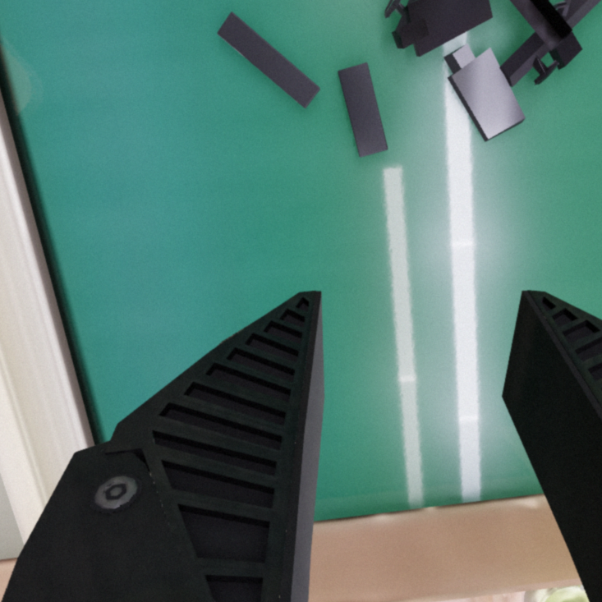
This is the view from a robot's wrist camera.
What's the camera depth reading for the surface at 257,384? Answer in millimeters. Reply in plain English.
The distance between the lens and the surface at 257,384 is 79 millimetres.

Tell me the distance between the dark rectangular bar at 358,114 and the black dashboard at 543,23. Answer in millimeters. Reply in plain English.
The distance of the dark rectangular bar at 358,114 from the black dashboard at 543,23 is about 66 millimetres.

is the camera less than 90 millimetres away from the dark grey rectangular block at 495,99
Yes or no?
No.

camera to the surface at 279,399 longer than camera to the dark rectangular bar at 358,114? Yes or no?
No.

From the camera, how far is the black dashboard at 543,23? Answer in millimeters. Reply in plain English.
The image puts the black dashboard at 543,23 at a depth of 158 millimetres.

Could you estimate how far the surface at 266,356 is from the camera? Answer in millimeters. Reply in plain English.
The surface at 266,356 sits 83 millimetres from the camera.

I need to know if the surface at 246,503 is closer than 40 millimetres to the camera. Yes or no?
No.

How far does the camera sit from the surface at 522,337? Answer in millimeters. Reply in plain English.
From the look of it, the surface at 522,337 is 97 millimetres from the camera.

